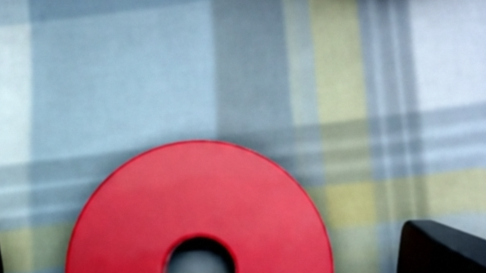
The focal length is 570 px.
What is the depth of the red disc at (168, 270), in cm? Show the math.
Actual size: about 4.4 cm
Endpoints: (65, 270), (333, 270)
Apparent size = 333 - 65 = 268 px
Distance from the camera = focal length * actual size / apparent size = 570 * 4.4 / 268 = 9.4 cm
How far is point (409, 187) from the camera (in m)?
0.101
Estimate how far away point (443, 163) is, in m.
0.102
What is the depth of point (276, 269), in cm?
9.2
